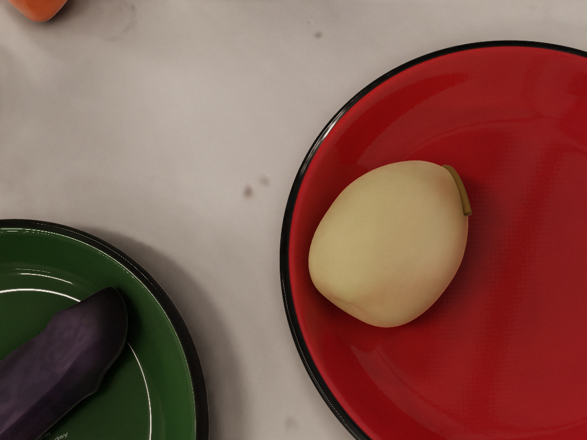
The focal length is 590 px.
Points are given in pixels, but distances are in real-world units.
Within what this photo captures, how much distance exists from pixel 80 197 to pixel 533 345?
270 millimetres

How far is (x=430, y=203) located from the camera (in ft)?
0.901

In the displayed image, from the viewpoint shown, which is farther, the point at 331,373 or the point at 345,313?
the point at 345,313

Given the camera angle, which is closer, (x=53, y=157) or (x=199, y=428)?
(x=199, y=428)

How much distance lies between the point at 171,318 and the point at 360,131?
0.144 m

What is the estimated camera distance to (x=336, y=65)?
0.372m

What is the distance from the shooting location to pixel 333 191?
0.327 meters

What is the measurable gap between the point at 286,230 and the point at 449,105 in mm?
127

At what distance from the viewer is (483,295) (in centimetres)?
31.9

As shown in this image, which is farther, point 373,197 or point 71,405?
point 71,405

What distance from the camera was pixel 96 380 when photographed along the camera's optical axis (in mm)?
305

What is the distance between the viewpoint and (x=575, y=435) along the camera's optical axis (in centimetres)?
29.4

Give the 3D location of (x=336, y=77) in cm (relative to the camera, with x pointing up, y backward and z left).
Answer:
(8.9, -37.0, -2.7)

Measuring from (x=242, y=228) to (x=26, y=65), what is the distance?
0.607 feet

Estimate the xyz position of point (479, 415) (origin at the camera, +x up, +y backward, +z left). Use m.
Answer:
(-0.100, -0.301, -0.095)

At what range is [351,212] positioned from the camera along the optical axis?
279mm

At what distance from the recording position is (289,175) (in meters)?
0.351
